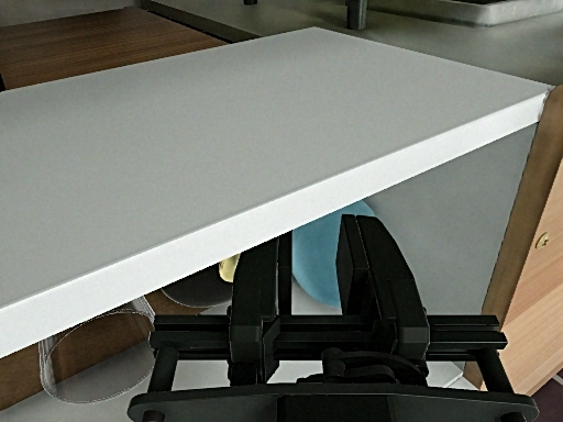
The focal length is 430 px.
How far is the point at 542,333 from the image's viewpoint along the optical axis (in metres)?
0.248

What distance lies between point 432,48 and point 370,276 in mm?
193

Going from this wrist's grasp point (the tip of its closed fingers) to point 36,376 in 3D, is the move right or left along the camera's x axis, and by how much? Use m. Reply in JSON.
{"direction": "left", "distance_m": 0.145}

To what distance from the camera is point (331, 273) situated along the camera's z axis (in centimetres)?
28.4

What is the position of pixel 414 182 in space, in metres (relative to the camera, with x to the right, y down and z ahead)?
(0.067, -0.014, 0.219)

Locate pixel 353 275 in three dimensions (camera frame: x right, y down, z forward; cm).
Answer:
(2.2, 1.9, 12.9)

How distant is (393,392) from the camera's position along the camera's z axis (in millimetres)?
101

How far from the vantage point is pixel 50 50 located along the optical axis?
349 mm

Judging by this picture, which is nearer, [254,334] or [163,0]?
[254,334]

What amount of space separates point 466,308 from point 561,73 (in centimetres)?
12.7

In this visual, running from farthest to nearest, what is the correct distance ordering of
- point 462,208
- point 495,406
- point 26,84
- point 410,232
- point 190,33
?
point 190,33 > point 26,84 > point 410,232 > point 462,208 > point 495,406

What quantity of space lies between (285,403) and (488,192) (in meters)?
0.131

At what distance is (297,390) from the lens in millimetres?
102

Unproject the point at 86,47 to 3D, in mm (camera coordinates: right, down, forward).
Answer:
(-158, -132, 348)

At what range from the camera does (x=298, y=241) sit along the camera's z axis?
0.293m

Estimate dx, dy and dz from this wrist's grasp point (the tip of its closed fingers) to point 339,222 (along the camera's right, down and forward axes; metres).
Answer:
(0.025, -0.003, 0.123)

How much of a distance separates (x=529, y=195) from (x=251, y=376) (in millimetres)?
127

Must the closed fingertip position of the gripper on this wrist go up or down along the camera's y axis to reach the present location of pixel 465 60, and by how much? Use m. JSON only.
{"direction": "up", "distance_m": 0.094}

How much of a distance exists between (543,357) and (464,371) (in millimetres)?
81

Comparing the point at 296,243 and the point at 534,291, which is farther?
the point at 296,243

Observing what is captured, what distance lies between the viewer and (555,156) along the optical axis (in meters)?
0.152

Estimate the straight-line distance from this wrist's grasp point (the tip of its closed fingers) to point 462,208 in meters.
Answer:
0.084

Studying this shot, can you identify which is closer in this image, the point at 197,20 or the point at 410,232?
the point at 410,232

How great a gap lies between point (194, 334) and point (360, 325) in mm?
47

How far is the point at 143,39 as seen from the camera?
36.2 cm

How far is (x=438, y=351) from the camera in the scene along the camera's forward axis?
12.4 centimetres

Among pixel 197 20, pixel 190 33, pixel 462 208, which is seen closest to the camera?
pixel 462 208
